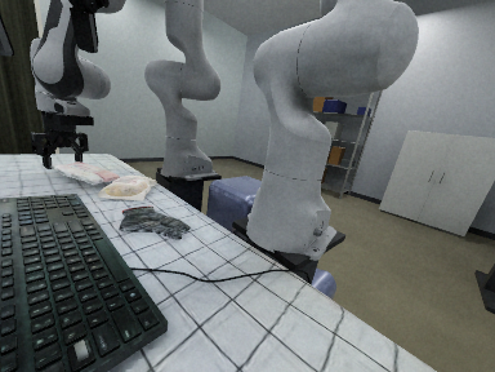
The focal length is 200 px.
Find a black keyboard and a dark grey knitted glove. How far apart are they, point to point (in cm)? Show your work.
Black keyboard: pixel (93, 322), depth ~ 19.6 cm
Dark grey knitted glove: pixel (138, 224), depth ~ 39.5 cm
Difference in the image plane ~ 7.9 cm
Depth difference = 39.5 - 19.6 = 19.9 cm
Total distance = sqrt(difference in the image plane**2 + depth difference**2) = sqrt(7.9**2 + 19.9**2) = 21.4 cm
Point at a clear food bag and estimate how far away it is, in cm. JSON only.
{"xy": [134, 185], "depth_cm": 52.7}
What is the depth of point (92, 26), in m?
0.220
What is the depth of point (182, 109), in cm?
68.1
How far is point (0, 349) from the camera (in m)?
0.162
